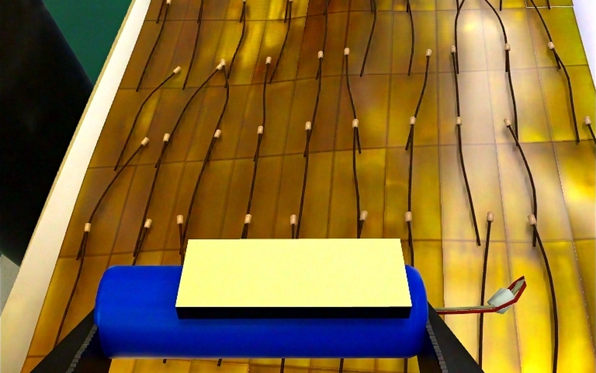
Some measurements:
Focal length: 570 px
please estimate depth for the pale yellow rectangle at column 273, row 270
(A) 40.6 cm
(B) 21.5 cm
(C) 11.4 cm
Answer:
C
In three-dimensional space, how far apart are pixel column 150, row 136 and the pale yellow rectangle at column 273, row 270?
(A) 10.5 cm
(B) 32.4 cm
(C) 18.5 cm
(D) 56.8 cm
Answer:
C
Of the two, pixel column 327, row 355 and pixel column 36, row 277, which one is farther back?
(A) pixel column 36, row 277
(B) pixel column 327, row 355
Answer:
A
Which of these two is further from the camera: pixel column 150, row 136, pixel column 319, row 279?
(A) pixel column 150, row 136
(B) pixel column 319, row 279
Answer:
A
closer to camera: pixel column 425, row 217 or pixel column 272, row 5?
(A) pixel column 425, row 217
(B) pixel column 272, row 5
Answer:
A
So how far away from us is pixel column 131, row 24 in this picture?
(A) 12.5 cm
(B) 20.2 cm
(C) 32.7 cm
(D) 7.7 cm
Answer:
C
